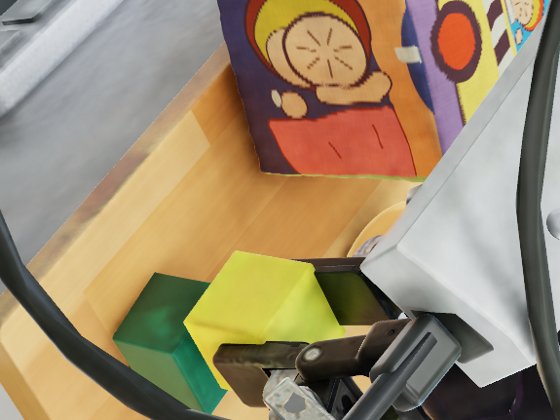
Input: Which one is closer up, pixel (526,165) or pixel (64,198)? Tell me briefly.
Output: Pixel (526,165) is the nearer one.
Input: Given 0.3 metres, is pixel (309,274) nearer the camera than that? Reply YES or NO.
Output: NO
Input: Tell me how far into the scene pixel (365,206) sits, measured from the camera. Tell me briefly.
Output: 0.762 metres, roughly.
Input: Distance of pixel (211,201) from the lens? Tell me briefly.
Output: Maybe 0.705 metres.
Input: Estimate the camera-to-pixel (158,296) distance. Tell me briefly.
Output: Looks like 0.675 metres.
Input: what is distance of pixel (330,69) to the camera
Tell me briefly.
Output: It's roughly 0.682 metres from the lens.
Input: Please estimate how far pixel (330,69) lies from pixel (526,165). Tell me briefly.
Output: roughly 0.257 metres
